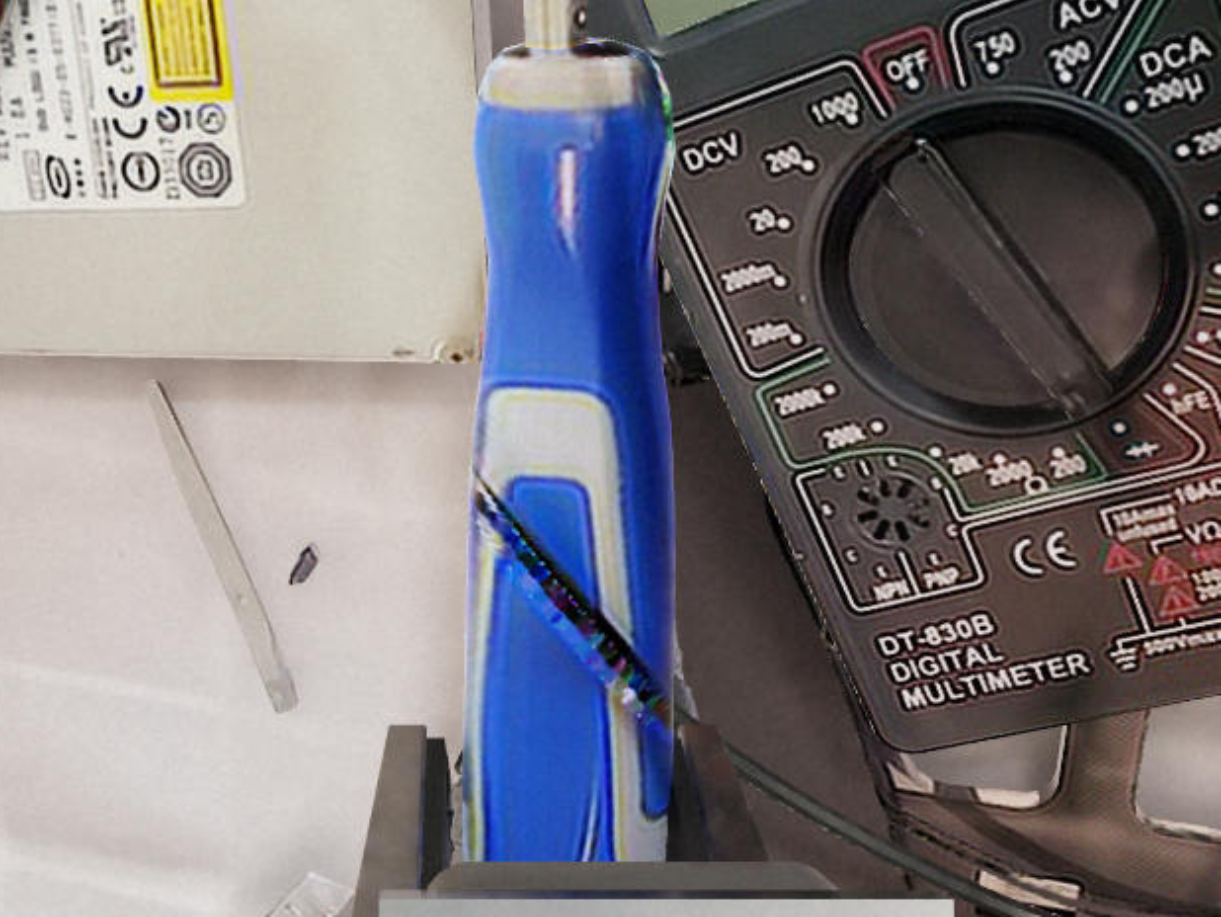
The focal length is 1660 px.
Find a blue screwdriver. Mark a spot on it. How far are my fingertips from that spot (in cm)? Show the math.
Where the fingertips would meet: at (551, 831), depth ≈ 17.9 cm
Blue screwdriver: at (552, 572), depth ≈ 15.2 cm
Ahead = object depth - fingertip depth = 15.2 - 17.9 = -2.7 cm
Right of the fingertips ≈ -0.1 cm
Down from the fingertips ≈ -3.1 cm
Distance = √(ahead² + right² + down²) = √((-2.7)² + (-0.1)² + (-3.1)²) = 4.1 cm
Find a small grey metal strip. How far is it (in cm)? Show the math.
Pixel: (273, 665)
Opposite edges: (150, 381), (291, 711)
Size in pixels = √((291 - 150)² + (711 - 381)²) = 359 px
Physical size ≈ 5.9 cm
Depth = focal length · physical size / size in pixels = 1660 · 5.9 / 359 = 27.3 cm
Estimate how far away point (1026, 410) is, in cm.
18.9
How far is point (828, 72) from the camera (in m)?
0.18
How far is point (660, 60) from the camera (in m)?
0.18
